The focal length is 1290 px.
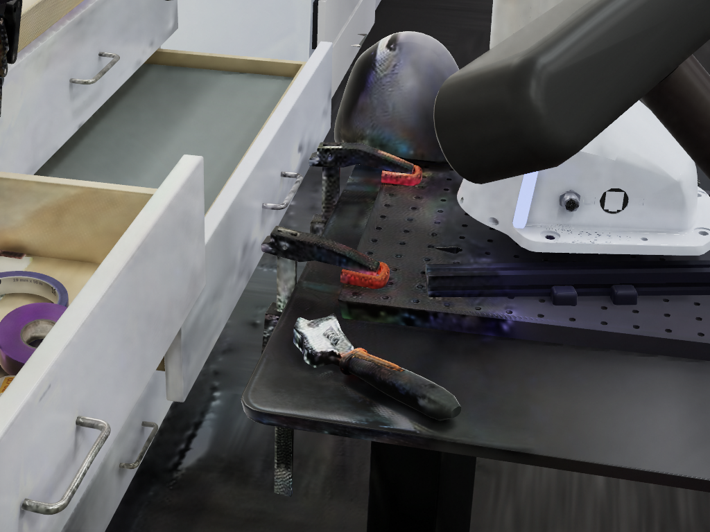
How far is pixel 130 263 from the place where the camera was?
1007 mm

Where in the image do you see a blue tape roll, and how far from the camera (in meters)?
(44,283), 1.136 meters

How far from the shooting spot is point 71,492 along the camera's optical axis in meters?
0.850

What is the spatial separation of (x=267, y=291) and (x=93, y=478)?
3.199 ft

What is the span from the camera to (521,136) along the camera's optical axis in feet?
1.067

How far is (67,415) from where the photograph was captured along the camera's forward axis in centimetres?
90.6

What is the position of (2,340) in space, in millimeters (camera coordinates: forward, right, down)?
(1028, -281, 59)

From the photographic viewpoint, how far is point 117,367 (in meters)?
1.005

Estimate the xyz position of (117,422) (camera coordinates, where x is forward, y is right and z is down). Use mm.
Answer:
(1022, -188, 124)

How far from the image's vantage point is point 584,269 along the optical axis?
3.550 ft

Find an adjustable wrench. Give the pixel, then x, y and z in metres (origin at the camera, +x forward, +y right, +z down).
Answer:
(404, 387), at (0.935, 0.036, 0.088)

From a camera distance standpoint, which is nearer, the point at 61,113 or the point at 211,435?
the point at 61,113

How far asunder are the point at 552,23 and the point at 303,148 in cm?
145.4

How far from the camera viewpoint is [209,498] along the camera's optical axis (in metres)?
2.039

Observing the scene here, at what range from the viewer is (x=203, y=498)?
2.039m

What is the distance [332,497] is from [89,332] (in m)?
1.177

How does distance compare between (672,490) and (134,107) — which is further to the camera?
(672,490)

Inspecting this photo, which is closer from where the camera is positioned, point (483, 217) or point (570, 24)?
point (570, 24)

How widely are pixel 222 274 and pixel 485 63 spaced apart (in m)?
1.101
